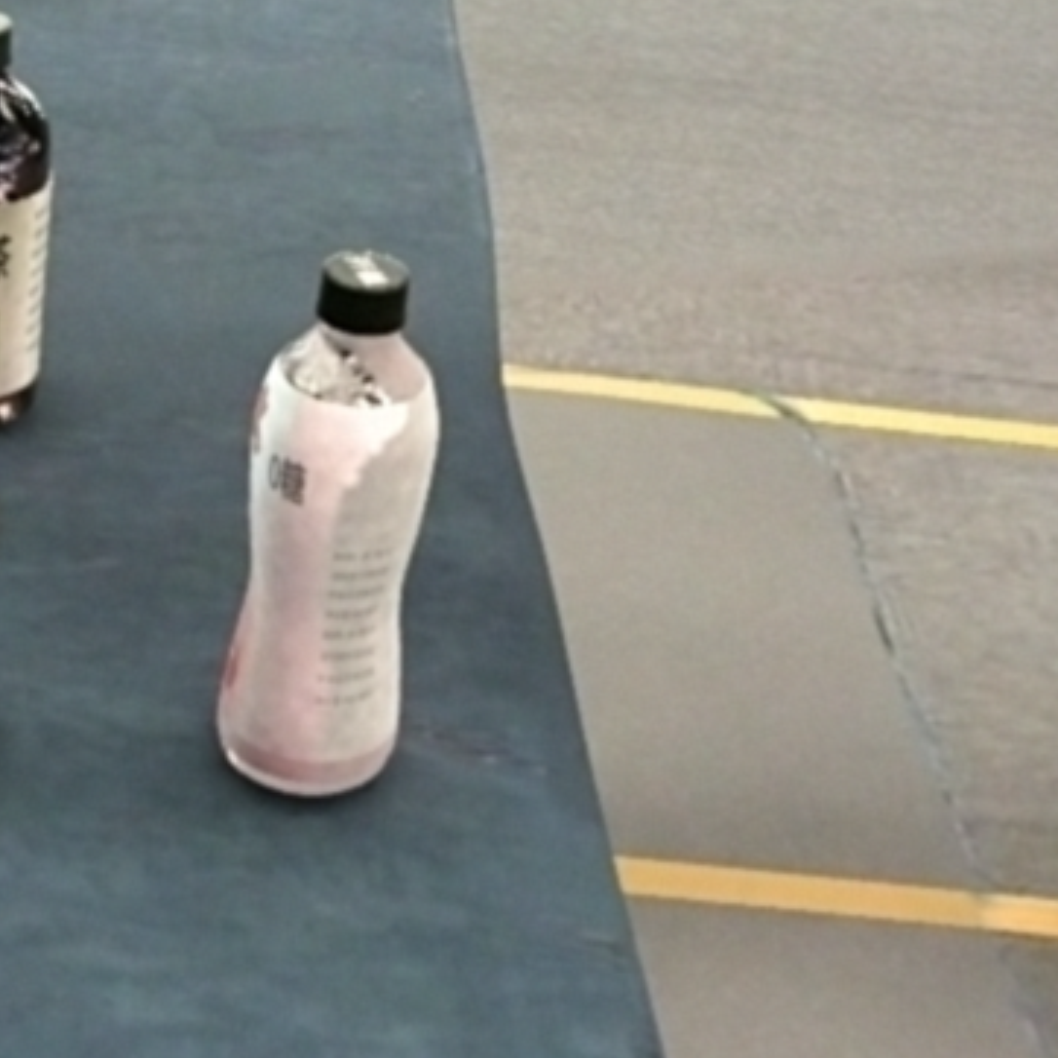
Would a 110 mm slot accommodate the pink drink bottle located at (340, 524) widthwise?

Yes.

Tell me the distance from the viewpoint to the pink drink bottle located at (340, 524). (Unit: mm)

865 mm.

